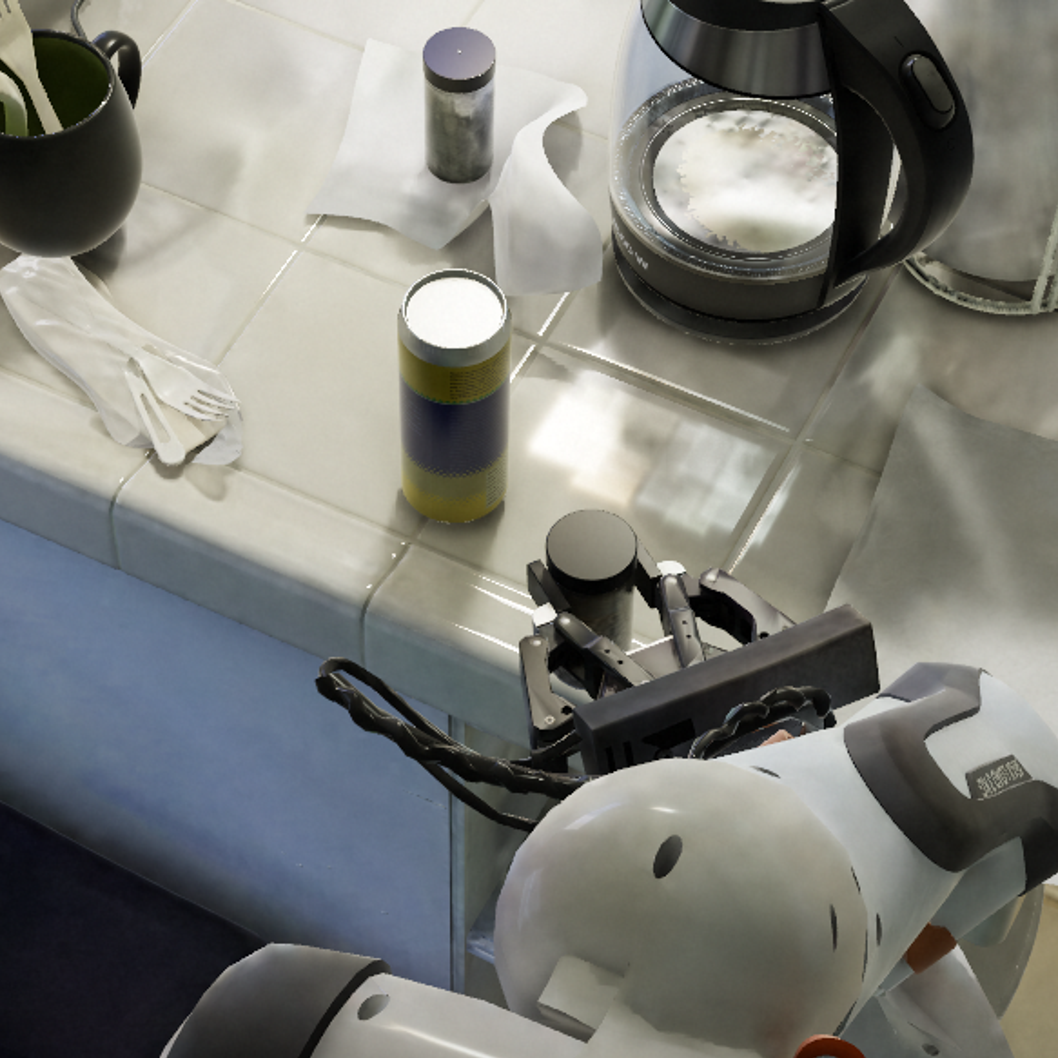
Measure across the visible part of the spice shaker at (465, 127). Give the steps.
Real size: about 3.9 cm
Edge pixels: (425, 127), (493, 127)
Size in pixels = 493 - 425 = 68 px
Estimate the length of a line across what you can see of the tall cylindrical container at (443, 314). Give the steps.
Real size: about 5.6 cm
Edge pixels: (399, 395), (509, 395)
Size in pixels = 509 - 399 = 110 px
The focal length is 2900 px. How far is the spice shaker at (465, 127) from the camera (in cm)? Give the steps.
Depth = focal length * real size / size in pixels = 2900 * 3.9 / 68 = 166.3 cm
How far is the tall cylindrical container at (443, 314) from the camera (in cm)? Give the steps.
Depth = focal length * real size / size in pixels = 2900 * 5.6 / 110 = 147.6 cm
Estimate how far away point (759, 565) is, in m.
1.527
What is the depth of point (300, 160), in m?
1.685
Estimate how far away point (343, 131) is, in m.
1.698
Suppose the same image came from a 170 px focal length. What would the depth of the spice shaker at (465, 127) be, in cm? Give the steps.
Depth = focal length * real size / size in pixels = 170 * 3.9 / 68 = 9.8 cm
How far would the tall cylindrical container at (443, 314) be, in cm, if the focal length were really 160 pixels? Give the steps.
Depth = focal length * real size / size in pixels = 160 * 5.6 / 110 = 8.1 cm
